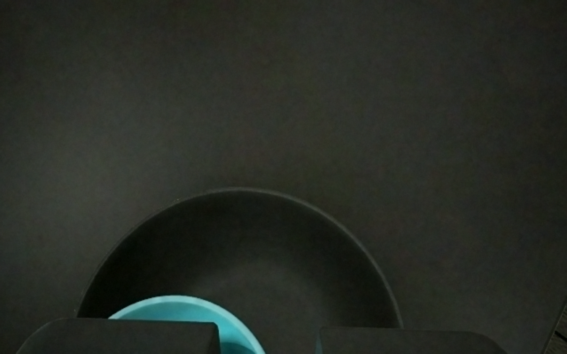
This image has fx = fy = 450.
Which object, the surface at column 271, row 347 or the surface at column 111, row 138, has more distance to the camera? surface at column 111, row 138
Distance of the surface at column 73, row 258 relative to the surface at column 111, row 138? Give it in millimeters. 94
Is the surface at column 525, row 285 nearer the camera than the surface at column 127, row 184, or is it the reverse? surface at column 525, row 285
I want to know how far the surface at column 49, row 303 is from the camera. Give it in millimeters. 306
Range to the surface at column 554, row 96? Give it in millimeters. 316
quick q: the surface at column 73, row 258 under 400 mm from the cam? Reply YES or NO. YES
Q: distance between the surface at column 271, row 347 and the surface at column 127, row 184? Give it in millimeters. 157
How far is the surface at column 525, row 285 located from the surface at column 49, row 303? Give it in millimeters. 310
